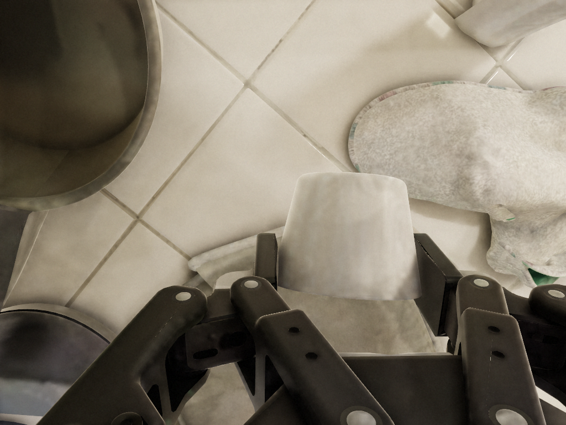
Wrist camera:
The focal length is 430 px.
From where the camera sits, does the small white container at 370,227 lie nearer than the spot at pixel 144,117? yes
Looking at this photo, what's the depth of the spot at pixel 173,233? about 283 mm
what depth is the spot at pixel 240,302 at about 114 mm
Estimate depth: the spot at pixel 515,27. about 231 mm
